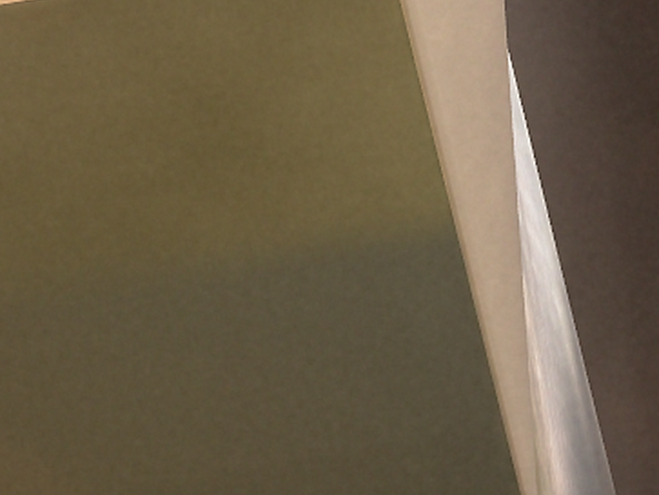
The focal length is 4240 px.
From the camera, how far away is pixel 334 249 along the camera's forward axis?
1.047 meters

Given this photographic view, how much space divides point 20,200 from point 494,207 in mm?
159

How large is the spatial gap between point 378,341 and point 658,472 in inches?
22.23

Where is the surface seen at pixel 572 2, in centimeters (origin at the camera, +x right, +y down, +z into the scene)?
(10.3, -10.4, 180.2)

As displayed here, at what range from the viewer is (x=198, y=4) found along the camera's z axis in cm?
99.4

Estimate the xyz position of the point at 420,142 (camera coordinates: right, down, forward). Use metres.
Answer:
(0.022, -0.025, 1.023)

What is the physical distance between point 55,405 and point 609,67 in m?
0.720

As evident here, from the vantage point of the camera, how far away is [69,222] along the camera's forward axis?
3.416 feet

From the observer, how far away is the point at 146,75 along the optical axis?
39.72 inches

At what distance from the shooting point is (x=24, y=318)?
1.064 m

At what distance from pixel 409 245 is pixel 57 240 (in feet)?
0.285

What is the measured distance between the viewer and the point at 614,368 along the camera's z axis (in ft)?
5.439

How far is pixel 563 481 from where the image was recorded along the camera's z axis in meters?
1.288

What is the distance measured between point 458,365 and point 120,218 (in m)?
0.097

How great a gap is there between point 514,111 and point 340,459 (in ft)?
0.955

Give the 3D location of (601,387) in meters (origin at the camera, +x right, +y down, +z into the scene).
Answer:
(0.106, 0.054, 1.653)

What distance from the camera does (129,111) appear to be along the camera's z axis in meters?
1.017

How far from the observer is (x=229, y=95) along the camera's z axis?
1.013m

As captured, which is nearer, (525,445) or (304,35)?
(304,35)
